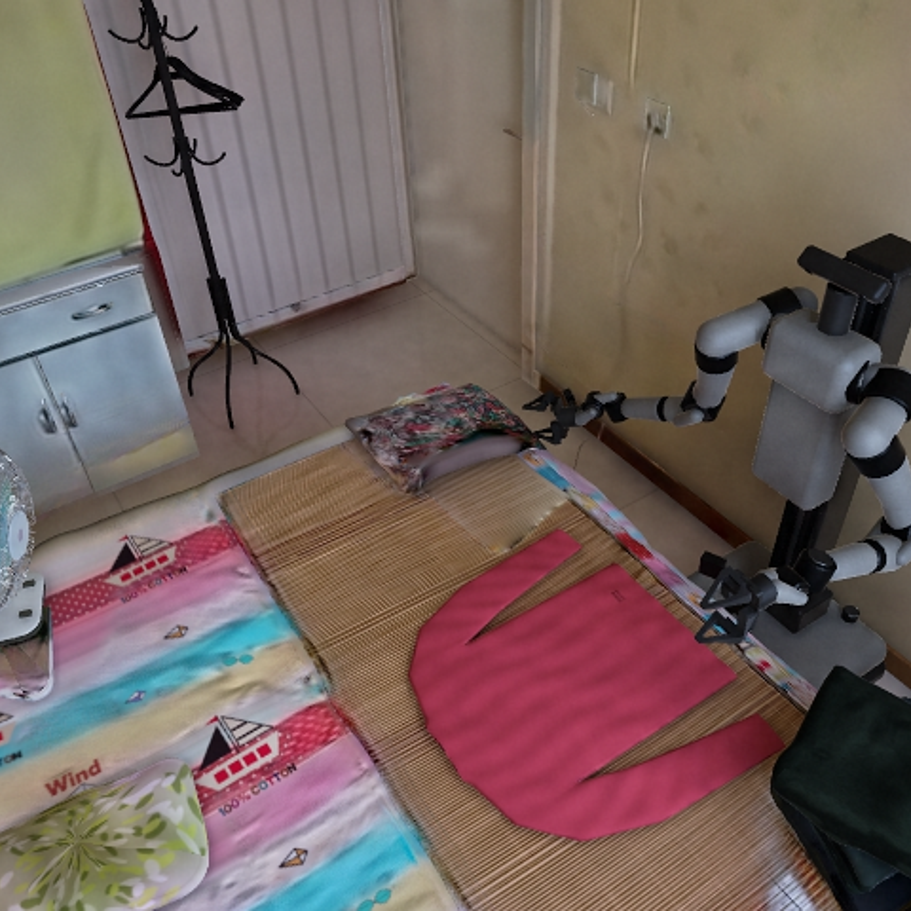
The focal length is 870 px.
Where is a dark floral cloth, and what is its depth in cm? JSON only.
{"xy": [424, 454], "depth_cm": 226.5}
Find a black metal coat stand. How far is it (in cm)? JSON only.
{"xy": [221, 312], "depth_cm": 321.1}
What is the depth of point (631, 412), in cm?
221.4
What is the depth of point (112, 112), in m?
2.50
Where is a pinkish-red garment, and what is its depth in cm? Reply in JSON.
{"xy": [566, 710], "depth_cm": 171.7}
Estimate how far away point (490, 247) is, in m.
3.51
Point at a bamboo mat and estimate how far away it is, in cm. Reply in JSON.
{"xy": [388, 558], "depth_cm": 206.7}
